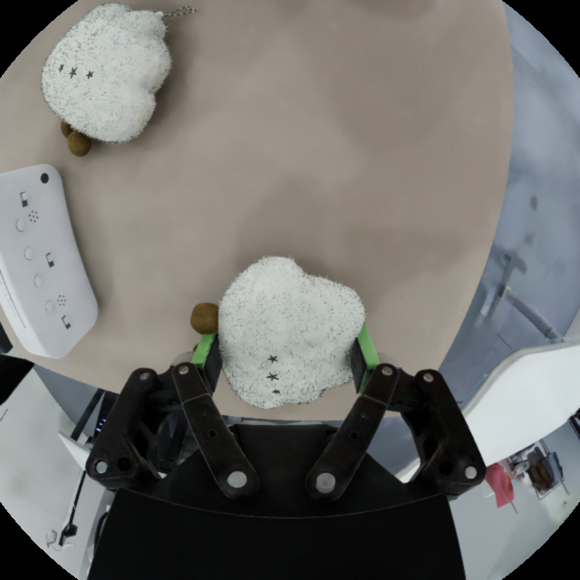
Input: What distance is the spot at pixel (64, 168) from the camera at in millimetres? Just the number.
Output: 113
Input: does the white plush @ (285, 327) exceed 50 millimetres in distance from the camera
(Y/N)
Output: Y
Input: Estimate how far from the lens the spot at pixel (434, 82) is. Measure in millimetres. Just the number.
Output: 94
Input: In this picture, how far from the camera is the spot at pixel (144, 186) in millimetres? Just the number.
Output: 127
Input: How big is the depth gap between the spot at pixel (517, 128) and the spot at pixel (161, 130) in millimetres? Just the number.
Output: 587
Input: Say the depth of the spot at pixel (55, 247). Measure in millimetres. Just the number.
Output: 118
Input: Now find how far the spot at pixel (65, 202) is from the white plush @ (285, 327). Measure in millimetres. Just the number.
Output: 187
